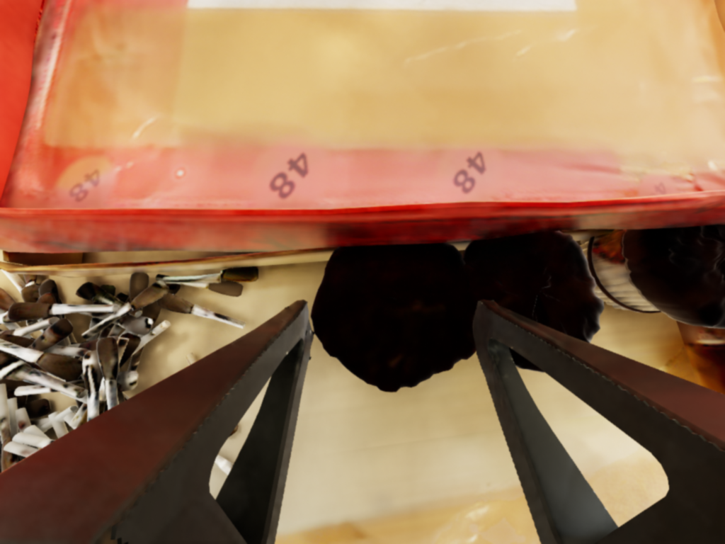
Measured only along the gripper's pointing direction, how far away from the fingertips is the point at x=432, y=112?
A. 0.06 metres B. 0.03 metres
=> A
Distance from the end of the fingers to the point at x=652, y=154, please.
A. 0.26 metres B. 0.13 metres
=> B
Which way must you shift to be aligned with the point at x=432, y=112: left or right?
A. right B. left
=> A
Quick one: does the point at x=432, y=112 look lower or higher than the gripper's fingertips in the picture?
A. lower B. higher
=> B
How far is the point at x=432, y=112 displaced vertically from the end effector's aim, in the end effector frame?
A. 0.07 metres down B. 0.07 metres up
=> B
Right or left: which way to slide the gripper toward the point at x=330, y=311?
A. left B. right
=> A
